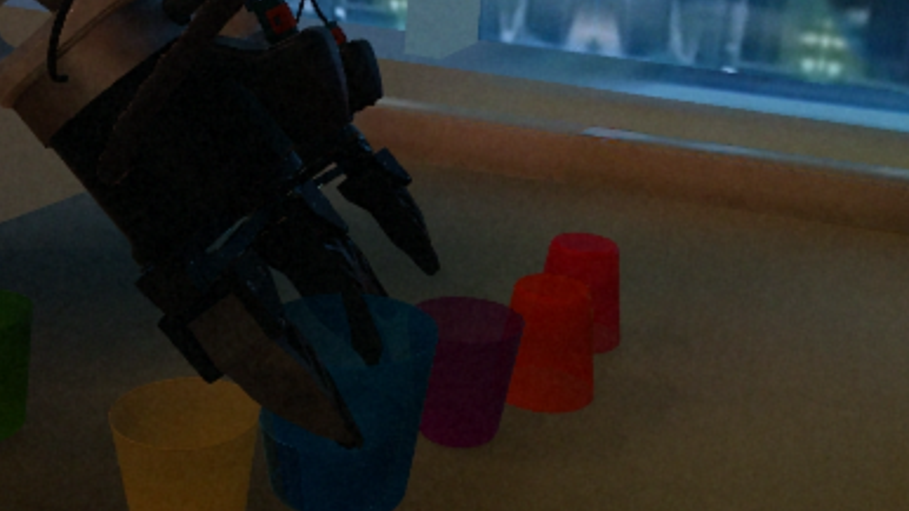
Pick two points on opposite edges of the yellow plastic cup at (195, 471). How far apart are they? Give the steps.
Actual size ≈ 6.6 cm
Opposite edges: (124, 487), (251, 459)
Size in the image = √((251 - 124)² + (487 - 459)²) = 130 px
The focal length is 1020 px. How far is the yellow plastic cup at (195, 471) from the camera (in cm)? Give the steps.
Distance from the camera = focal length · actual size / size in the image = 1020 · 6.6 / 130 = 51.8 cm
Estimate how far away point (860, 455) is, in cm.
69.4
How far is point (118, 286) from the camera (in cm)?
90.9
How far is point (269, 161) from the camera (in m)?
0.399
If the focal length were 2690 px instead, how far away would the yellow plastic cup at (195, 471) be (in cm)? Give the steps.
Distance from the camera = focal length · actual size / size in the image = 2690 · 6.6 / 130 = 136.6 cm
